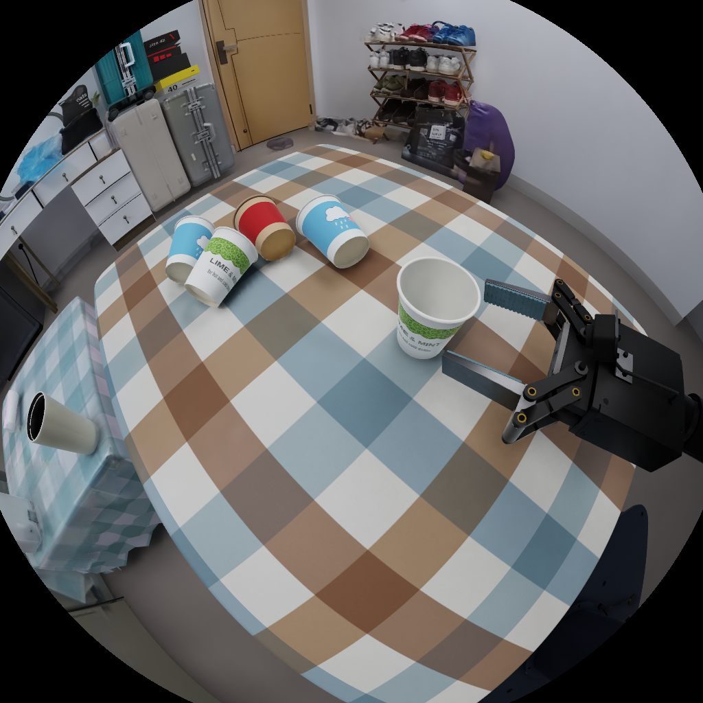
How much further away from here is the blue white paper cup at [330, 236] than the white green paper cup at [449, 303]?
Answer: That's about 1.5in.
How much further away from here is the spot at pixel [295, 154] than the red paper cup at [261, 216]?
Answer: That's about 9.5in.
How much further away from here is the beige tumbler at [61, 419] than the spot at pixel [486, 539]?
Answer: That's about 1.4in.
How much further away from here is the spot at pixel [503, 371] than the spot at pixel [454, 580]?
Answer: That's about 3.7in.
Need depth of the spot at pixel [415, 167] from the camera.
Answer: 54.1in or so.
